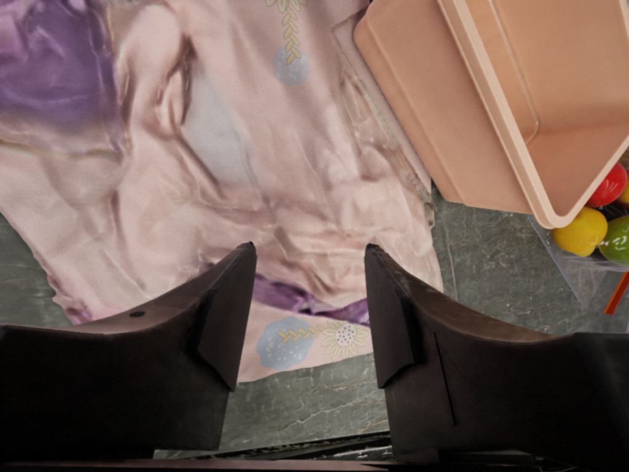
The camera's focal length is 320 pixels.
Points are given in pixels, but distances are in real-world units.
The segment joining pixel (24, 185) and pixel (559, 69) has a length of 56.6 centimetres.
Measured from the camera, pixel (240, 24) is 30.4 centimetres away.
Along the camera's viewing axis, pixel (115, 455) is 5.6 centimetres out.
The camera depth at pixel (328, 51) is 34.2 centimetres.
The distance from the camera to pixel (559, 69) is 38.7 centimetres.
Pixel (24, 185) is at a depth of 24.9 centimetres.
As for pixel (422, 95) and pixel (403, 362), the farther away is pixel (422, 95).
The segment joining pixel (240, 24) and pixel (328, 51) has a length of 9.4 centimetres.
